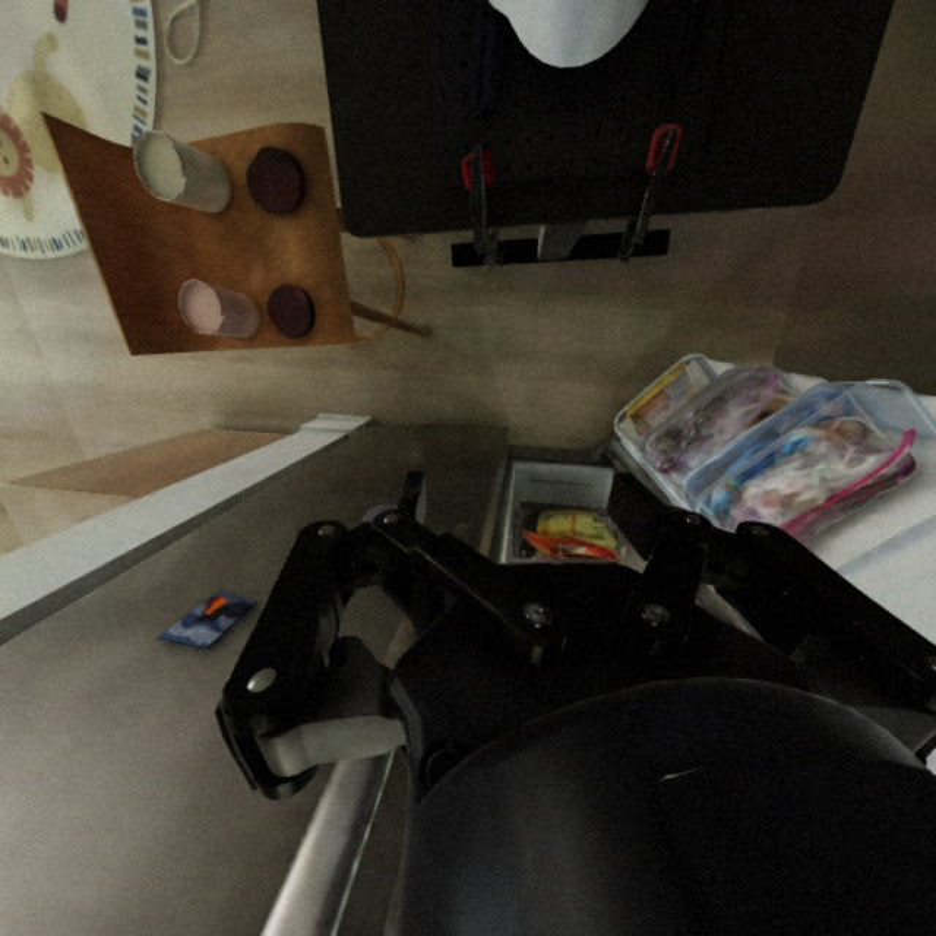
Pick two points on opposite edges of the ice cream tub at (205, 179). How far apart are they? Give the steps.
True size ≈ 9.4 cm
Edge pixels: (167, 201), (192, 147)
Apparent size = √((192 - 167)² + (201 - 147)²) = 60 px
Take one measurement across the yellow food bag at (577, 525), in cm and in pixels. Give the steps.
True size ≈ 19.7 cm
Edge pixels: (538, 519), (612, 532)
Apparent size = √((612 - 538)² + (532 - 519)²) = 75 px
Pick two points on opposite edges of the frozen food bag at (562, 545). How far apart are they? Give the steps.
True size ≈ 23.1 cm
Edge pixels: (526, 540), (617, 553)
Apparent size = √((617 - 526)² + (553 - 540)²) = 92 px
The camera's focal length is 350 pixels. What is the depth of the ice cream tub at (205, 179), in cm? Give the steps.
Distance from the camera = focal length · true size / apparent size = 350 · 9.4 / 60 = 54.8 cm
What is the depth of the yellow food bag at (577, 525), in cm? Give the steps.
Distance from the camera = focal length · true size / apparent size = 350 · 19.7 / 75 = 91.9 cm
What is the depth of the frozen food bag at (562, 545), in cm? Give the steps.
Distance from the camera = focal length · true size / apparent size = 350 · 23.1 / 92 = 87.9 cm
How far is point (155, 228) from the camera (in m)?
0.660
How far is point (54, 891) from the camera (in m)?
0.200
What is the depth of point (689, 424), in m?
0.684
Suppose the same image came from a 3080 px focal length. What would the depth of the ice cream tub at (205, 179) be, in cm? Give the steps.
Distance from the camera = focal length · true size / apparent size = 3080 · 9.4 / 60 = 482.5 cm
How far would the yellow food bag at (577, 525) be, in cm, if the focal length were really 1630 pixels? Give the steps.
Distance from the camera = focal length · true size / apparent size = 1630 · 19.7 / 75 = 428.1 cm
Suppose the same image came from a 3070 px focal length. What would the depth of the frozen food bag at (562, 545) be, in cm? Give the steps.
Distance from the camera = focal length · true size / apparent size = 3070 · 23.1 / 92 = 770.8 cm
